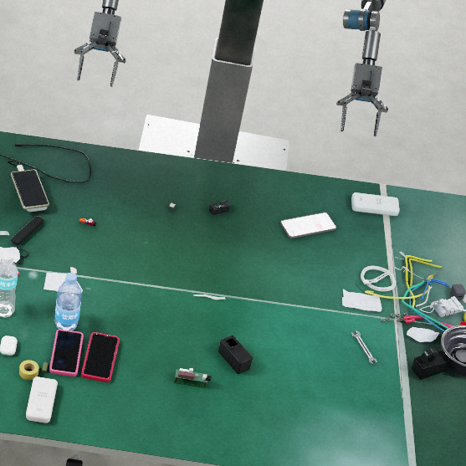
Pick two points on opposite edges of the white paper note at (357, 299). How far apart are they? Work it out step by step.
Actual size ≈ 11.9 cm
Opposite edges: (342, 297), (381, 304)
Size in pixels = √((381 − 342)² + (304 − 297)²) = 40 px
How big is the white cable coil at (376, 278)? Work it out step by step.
Actual size ≈ 10.8 cm
Opposite edges: (360, 278), (394, 278)
Size in pixels = 394 − 360 = 34 px
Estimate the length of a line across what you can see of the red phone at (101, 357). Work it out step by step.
Actual size ≈ 8.3 cm
Opposite edges: (86, 354), (115, 360)
Size in pixels = √((115 − 86)² + (360 − 354)²) = 30 px
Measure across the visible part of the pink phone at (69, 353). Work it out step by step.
Actual size ≈ 7.8 cm
Opposite edges: (52, 350), (80, 355)
Size in pixels = √((80 − 52)² + (355 − 350)²) = 28 px
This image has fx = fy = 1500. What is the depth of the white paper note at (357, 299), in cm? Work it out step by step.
Depth = focal length × actual size ÷ size in pixels = 1500 × 11.9 ÷ 40 = 446.2 cm
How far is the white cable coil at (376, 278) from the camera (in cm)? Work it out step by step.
Depth = focal length × actual size ÷ size in pixels = 1500 × 10.8 ÷ 34 = 476.5 cm
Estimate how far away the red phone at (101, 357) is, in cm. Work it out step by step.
Depth = focal length × actual size ÷ size in pixels = 1500 × 8.3 ÷ 30 = 415.0 cm
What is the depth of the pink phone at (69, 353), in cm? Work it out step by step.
Depth = focal length × actual size ÷ size in pixels = 1500 × 7.8 ÷ 28 = 417.9 cm
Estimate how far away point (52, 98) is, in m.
6.224
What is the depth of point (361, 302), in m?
4.483
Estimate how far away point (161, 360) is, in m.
4.226
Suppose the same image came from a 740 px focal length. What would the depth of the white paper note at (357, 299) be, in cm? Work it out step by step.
Depth = focal length × actual size ÷ size in pixels = 740 × 11.9 ÷ 40 = 220.2 cm
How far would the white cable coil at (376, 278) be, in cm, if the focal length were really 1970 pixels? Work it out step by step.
Depth = focal length × actual size ÷ size in pixels = 1970 × 10.8 ÷ 34 = 625.8 cm
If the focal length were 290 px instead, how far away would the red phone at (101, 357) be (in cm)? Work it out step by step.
Depth = focal length × actual size ÷ size in pixels = 290 × 8.3 ÷ 30 = 80.2 cm
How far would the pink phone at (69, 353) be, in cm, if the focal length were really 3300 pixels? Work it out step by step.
Depth = focal length × actual size ÷ size in pixels = 3300 × 7.8 ÷ 28 = 919.3 cm
